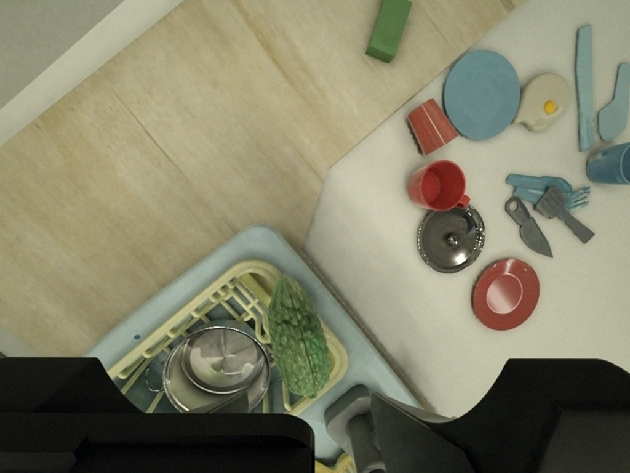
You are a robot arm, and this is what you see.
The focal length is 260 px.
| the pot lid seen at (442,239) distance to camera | 350 millimeters |
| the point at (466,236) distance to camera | 355 millimeters |
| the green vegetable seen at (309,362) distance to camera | 189 millimeters |
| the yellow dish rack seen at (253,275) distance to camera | 261 millimeters |
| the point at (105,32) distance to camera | 268 millimeters |
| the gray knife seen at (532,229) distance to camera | 369 millimeters |
